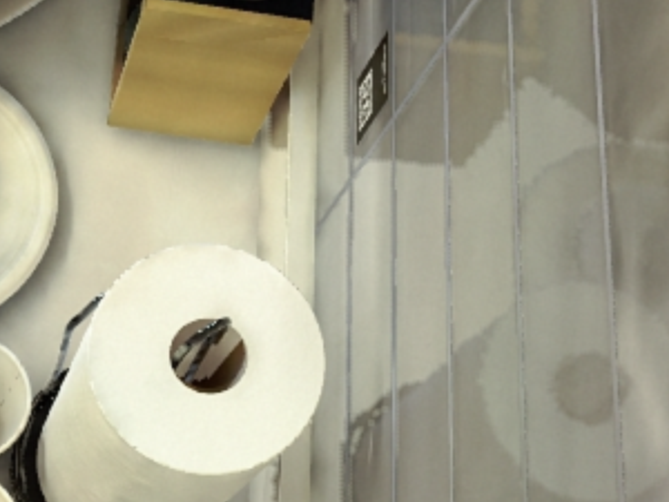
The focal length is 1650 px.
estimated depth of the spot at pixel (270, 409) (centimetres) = 92.6
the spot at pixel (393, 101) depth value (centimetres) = 103.4
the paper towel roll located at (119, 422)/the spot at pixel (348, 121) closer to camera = paper towel roll located at (119, 422)
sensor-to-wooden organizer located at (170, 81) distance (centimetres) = 123.8
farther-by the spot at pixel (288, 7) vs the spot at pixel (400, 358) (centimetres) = 20.4
